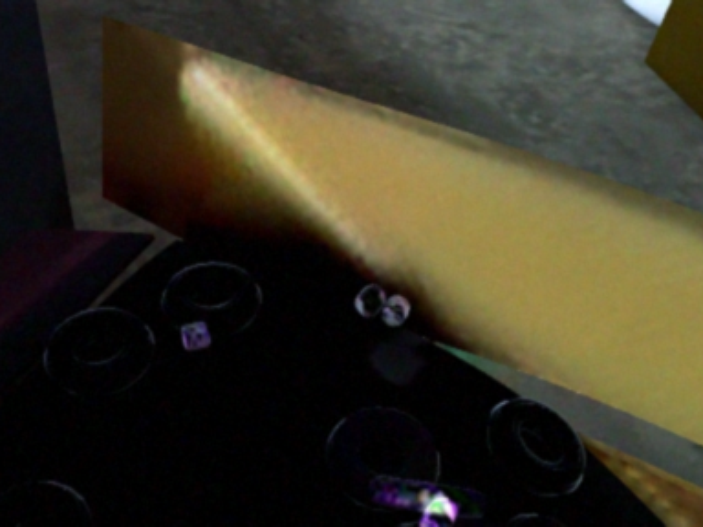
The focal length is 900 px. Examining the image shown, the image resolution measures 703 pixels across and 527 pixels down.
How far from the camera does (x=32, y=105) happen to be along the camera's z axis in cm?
62.6

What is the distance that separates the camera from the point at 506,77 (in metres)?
1.27

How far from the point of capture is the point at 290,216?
0.54 m

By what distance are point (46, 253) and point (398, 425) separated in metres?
0.28

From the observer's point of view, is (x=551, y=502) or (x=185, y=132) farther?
(x=185, y=132)

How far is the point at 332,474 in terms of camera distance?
0.40 meters

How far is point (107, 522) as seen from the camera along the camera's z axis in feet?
1.27

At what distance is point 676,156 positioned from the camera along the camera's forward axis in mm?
1165

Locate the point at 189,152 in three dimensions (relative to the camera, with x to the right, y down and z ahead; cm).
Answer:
(-10.2, -7.0, 56.8)

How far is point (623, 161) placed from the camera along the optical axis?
3.760ft

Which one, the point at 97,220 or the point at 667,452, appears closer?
the point at 667,452

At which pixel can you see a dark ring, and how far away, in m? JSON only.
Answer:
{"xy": [178, 299], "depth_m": 0.462}

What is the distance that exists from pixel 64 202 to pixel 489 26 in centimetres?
86.1

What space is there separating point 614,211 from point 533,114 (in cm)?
75.3

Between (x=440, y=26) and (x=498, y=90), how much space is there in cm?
17.9

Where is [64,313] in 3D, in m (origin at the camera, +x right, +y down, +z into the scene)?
(-0.161, 0.028, 0.505)

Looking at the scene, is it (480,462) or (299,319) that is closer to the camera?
(480,462)

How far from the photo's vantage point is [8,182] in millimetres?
658
